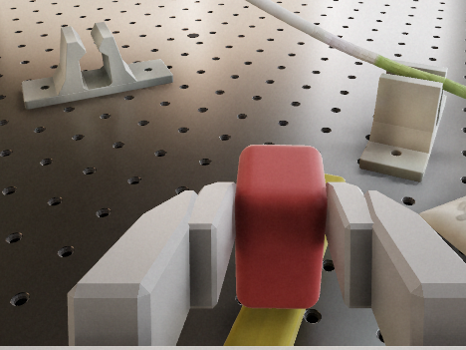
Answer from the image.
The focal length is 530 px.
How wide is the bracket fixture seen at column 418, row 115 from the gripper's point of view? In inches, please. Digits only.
1.3
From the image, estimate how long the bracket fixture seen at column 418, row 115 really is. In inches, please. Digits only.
2.0
